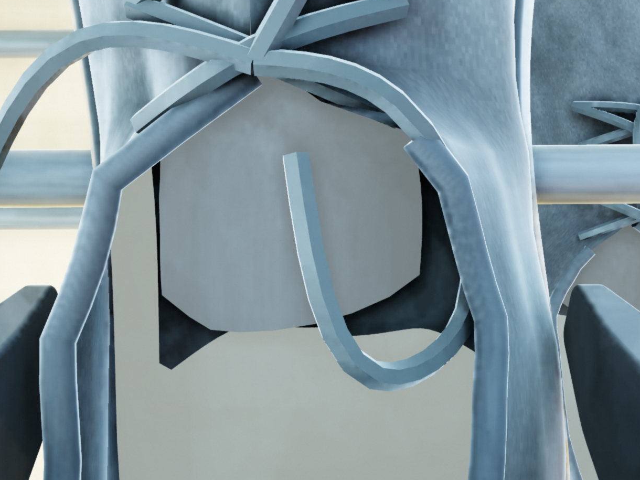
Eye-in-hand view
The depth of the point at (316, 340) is 5.4 in.
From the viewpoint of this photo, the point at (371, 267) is 4.7 in away.
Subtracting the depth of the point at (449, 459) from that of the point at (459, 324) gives -1.1 in.
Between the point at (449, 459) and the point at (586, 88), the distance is 7.7 in.
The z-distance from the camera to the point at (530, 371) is 4.3 in.
